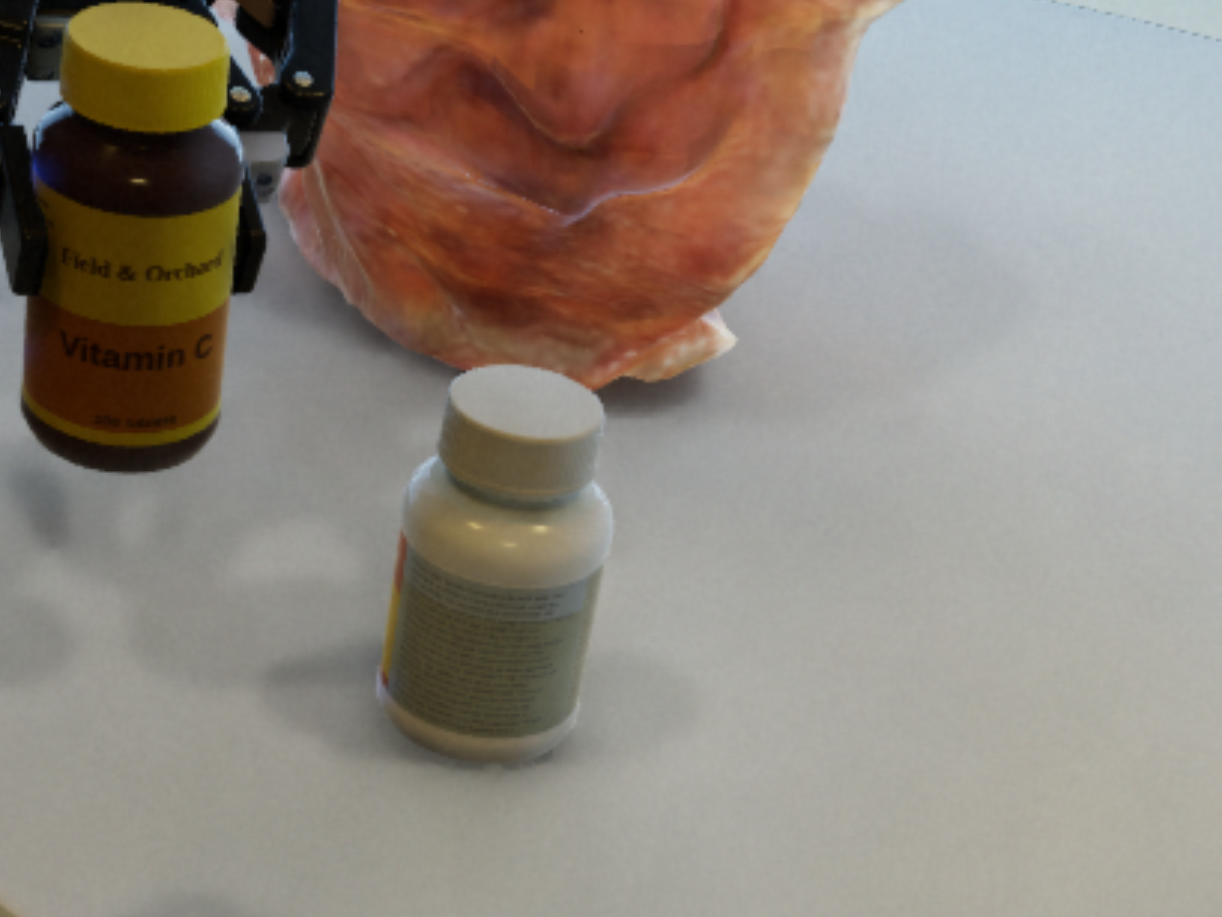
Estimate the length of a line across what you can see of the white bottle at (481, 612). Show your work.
Physical span ≈ 5.2 cm
Opposite edges: (391, 597), (591, 632)
Apparent span = √((591 − 391)² + (632 − 597)²) = 203 px
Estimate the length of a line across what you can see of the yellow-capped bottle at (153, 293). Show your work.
Physical span ≈ 4.5 cm
Opposite edges: (41, 283), (229, 301)
Apparent span = √((229 − 41)² + (301 − 283)²) = 189 px
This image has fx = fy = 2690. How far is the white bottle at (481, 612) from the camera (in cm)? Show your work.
Distance = focal length × physical span ÷ apparent span = 2690 × 5.2 ÷ 203 = 68.9 cm
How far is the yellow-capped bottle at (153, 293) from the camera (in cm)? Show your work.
Distance = focal length × physical span ÷ apparent span = 2690 × 4.5 ÷ 189 = 64.0 cm
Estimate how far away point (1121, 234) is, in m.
1.084
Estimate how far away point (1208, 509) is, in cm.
89.3
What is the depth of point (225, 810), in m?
0.672
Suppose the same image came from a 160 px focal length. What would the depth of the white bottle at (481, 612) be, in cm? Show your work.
Distance = focal length × physical span ÷ apparent span = 160 × 5.2 ÷ 203 = 4.1 cm
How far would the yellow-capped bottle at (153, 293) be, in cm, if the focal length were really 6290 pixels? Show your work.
Distance = focal length × physical span ÷ apparent span = 6290 × 4.5 ÷ 189 = 149.8 cm
